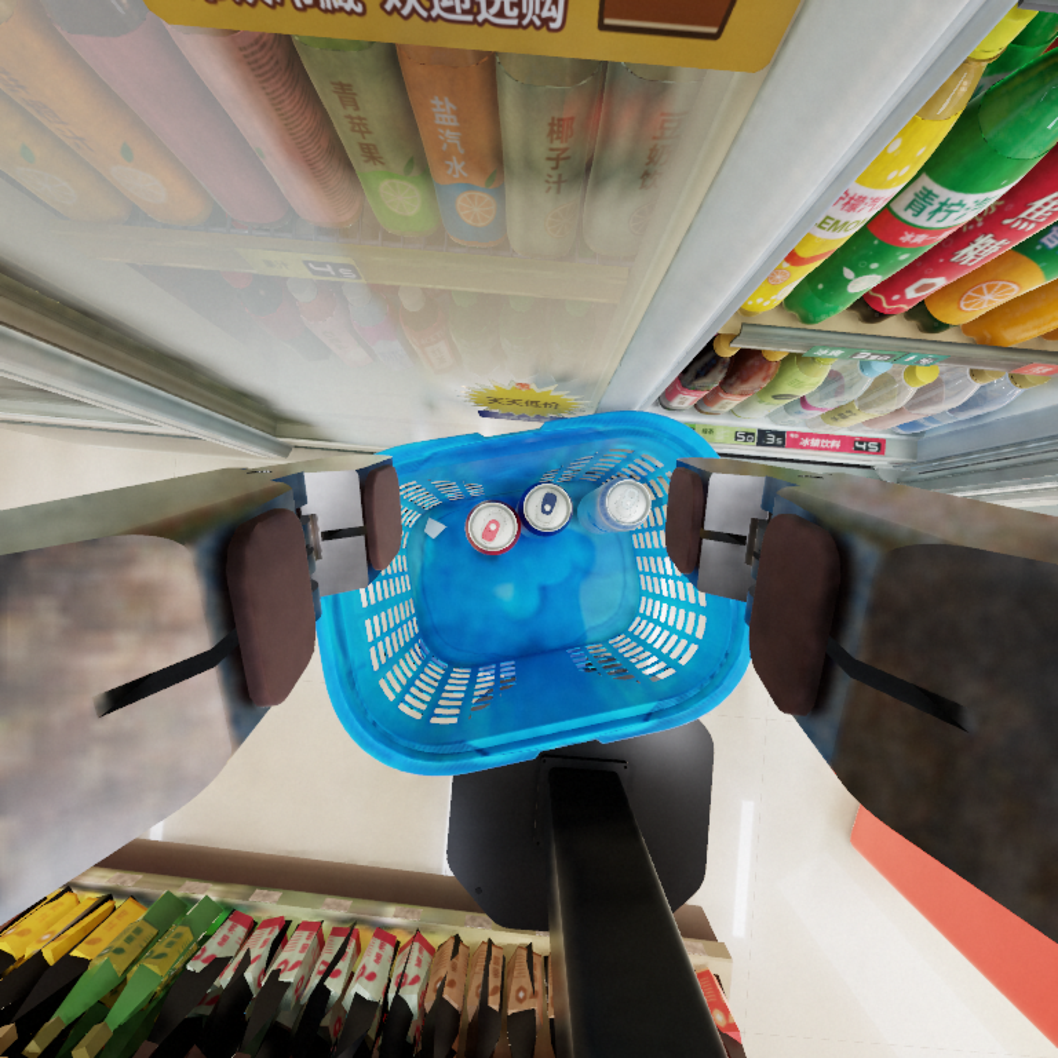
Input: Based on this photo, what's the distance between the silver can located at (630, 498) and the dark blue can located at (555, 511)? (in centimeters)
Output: about 9.0 centimeters
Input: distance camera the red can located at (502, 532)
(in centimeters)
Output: about 48.3 centimeters
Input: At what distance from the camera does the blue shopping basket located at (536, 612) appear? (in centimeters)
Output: about 64.5 centimeters
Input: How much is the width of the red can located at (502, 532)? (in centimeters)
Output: about 6.2 centimeters
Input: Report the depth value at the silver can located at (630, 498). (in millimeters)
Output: about 499 millimeters
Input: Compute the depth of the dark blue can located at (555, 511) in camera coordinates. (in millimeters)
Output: about 488 millimeters
